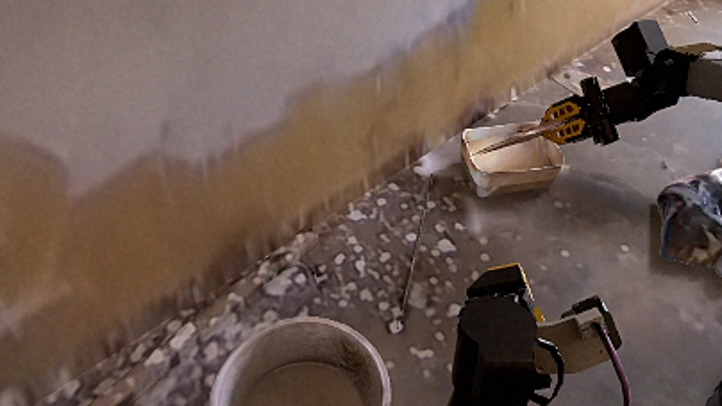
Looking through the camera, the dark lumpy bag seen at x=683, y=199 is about 42 in away.
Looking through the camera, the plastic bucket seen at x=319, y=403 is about 29 in away.
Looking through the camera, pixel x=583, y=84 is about 35 in away.
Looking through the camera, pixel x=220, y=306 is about 37 in away.
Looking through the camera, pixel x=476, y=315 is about 18 in away.
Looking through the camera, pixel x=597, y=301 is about 21 in away.
